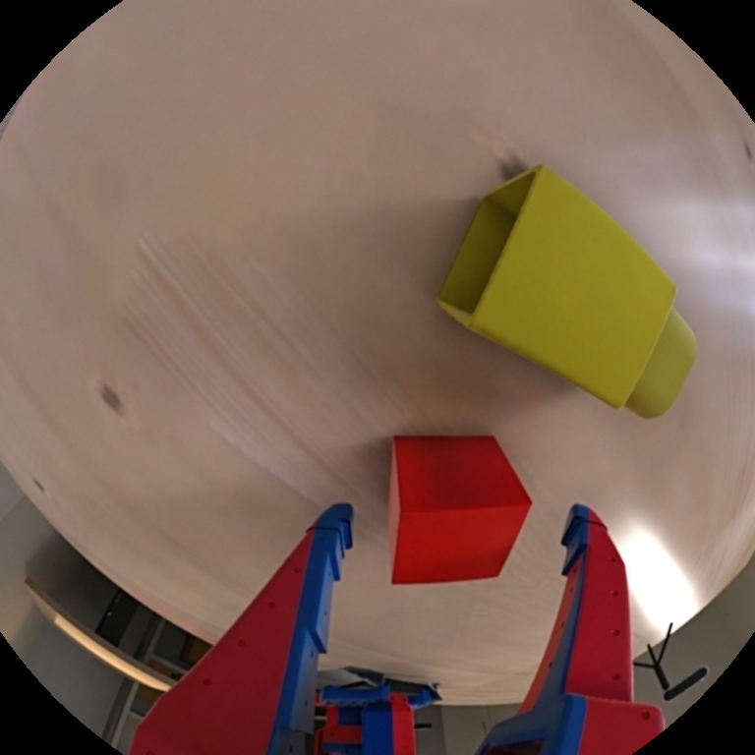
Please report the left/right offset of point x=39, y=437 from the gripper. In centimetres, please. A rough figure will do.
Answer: 19cm left
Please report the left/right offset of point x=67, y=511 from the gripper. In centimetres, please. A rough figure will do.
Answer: 20cm left
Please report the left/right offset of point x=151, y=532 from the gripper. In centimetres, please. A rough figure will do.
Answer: 12cm left
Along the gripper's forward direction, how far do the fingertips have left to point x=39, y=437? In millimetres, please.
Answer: approximately 14mm
